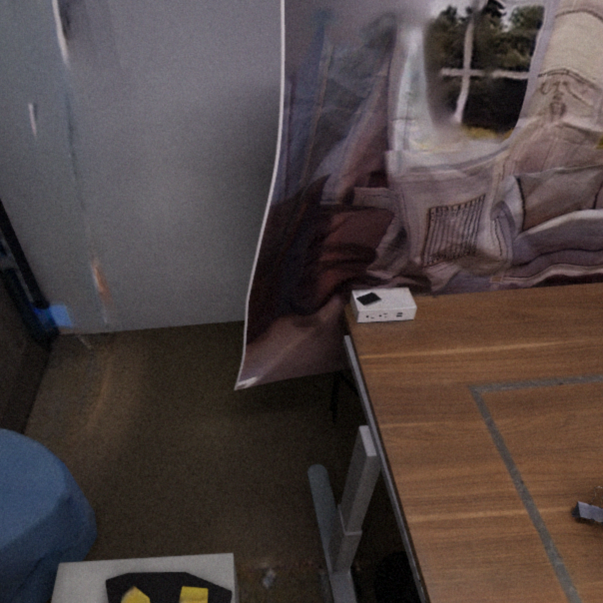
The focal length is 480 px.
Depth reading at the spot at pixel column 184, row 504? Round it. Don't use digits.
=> One hundred seventy-four centimetres
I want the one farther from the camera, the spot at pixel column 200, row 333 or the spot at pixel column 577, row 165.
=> The spot at pixel column 200, row 333
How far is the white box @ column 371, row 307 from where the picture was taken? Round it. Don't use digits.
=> One hundred nineteen centimetres
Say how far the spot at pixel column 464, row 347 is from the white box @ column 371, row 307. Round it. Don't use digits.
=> Twenty-two centimetres
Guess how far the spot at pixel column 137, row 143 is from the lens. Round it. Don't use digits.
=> One hundred fifty-five centimetres
